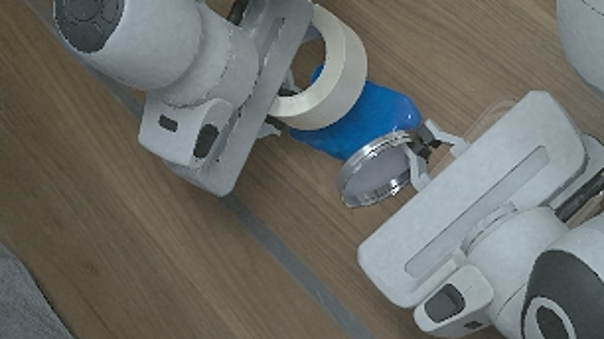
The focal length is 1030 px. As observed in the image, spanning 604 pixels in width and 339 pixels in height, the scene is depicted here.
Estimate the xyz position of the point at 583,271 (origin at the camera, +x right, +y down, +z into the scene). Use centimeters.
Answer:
(17.0, 6.2, 62.3)

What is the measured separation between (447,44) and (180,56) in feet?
1.141

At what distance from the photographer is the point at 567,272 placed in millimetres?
630

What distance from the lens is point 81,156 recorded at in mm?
1265

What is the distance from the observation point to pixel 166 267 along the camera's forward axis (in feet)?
3.816

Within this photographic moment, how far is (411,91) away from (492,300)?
359 millimetres

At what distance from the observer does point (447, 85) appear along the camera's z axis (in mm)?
1037

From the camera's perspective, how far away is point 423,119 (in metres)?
1.043

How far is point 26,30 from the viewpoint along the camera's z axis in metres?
1.364

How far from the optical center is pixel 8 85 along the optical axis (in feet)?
4.452

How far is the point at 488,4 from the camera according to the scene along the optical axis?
40.70 inches

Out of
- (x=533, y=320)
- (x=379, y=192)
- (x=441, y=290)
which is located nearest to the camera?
(x=533, y=320)

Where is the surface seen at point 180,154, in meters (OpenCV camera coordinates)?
(-0.103, -0.013, 0.879)

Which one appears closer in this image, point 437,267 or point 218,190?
point 437,267

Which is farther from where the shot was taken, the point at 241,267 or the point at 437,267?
the point at 241,267

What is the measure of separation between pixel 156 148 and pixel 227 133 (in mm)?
70

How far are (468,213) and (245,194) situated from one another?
0.391m
